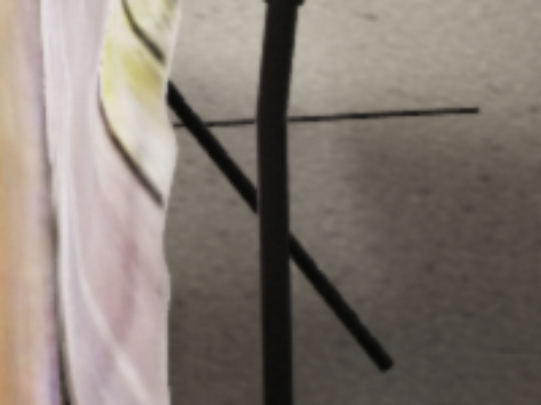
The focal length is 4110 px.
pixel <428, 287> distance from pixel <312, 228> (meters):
0.14
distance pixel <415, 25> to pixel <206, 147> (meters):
0.65
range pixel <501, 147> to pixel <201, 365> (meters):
0.49
